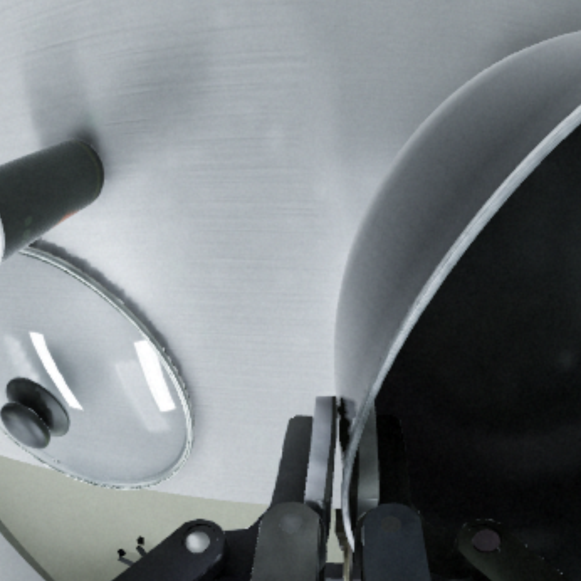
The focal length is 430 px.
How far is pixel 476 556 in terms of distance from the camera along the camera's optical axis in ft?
0.214

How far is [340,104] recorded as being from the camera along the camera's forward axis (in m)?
0.191

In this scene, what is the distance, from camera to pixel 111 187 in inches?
8.89

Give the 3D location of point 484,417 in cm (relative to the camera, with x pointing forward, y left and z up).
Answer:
(21.6, -10.6, -7.1)

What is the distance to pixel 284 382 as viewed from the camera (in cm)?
27.6

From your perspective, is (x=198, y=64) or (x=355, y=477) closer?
(x=355, y=477)

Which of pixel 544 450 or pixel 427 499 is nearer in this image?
pixel 427 499

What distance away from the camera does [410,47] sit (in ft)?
0.565

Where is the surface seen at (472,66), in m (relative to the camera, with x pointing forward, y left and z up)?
(0.171, -0.082, 0.106)

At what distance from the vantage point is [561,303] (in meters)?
0.179

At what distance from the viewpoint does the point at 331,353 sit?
260 mm

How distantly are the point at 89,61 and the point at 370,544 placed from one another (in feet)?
0.792

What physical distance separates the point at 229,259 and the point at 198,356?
0.075 m

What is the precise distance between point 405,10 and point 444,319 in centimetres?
14.5

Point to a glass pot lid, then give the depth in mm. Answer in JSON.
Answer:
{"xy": [113, 415], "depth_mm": 281}

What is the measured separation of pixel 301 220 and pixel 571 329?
15.2 centimetres

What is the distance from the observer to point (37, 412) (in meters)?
0.270

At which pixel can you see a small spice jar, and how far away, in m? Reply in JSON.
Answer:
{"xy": [66, 170], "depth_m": 0.187}

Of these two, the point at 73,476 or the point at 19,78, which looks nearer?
the point at 19,78
